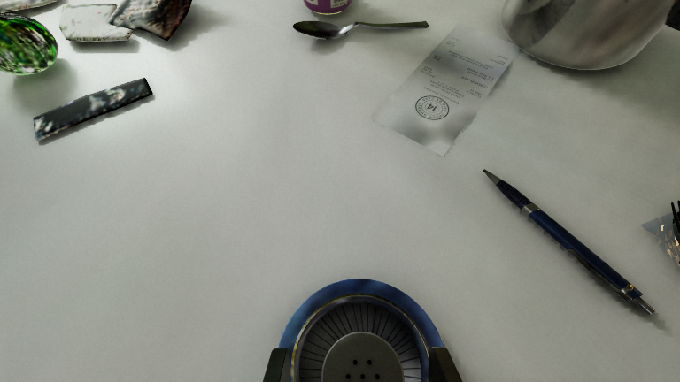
> Looking from the camera, how much further away is the silver spoon at pixel (322, 32) than the blue pen at pixel (519, 199)? (in metres)
It's 0.125 m farther away.
> Which of the blue ring at pixel (403, 302) or the till receipt at pixel (452, 98) is the shorter distance from the camera?
The blue ring is closer.
> Which of these is closer to the viewer: point (0, 147) or point (190, 271)?
That would be point (190, 271).
> Farther one, the black flat strip at pixel (126, 90) or point (174, 184)?
Farther: the black flat strip at pixel (126, 90)
> Measured from the camera, is point (37, 54) farther than point (3, 174)?
Yep
> What distance separates point (113, 42) from the camera? (in metres)
Close to 0.371 m.
> Along the viewing direction, how far away is point (604, 105)? (in metres)
I'd estimate 0.312 m.
> What distance is there between the silver spoon at pixel (322, 32) and the blue ring at pixel (403, 302)? (in metres)
0.323 m or so.
